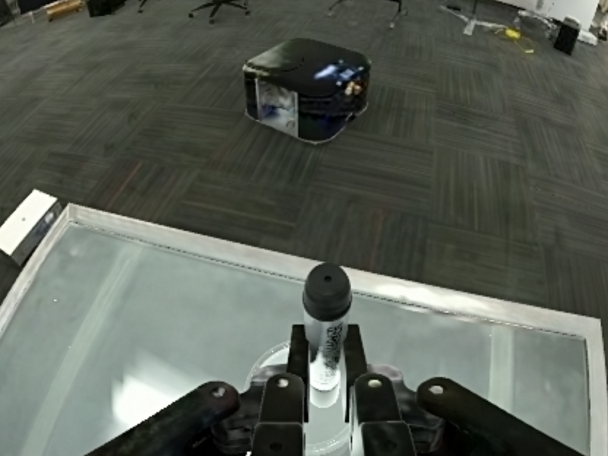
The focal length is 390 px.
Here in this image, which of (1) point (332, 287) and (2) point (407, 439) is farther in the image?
(1) point (332, 287)

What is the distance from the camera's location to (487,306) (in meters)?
0.350

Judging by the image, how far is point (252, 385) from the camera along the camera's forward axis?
11.7cm

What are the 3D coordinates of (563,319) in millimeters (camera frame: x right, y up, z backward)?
(272, -95, -336)

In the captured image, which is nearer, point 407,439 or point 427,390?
point 407,439

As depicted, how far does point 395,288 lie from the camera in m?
0.366

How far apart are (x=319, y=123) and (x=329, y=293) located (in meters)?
2.031

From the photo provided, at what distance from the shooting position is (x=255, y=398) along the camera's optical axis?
0.109 metres

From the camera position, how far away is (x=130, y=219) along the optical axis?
424mm

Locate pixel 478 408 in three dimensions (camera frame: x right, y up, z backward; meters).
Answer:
(0.048, -0.049, -0.091)

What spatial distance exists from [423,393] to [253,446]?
50 mm

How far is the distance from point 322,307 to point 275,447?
1.72 inches

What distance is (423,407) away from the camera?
9.9 cm

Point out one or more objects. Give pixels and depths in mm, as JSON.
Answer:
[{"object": "marker", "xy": [317, 294], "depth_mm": 109}]

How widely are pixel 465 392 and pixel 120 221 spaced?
0.421 metres

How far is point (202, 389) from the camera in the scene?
0.104 metres

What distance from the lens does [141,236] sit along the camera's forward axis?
1.341 ft

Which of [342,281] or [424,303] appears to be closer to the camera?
[342,281]
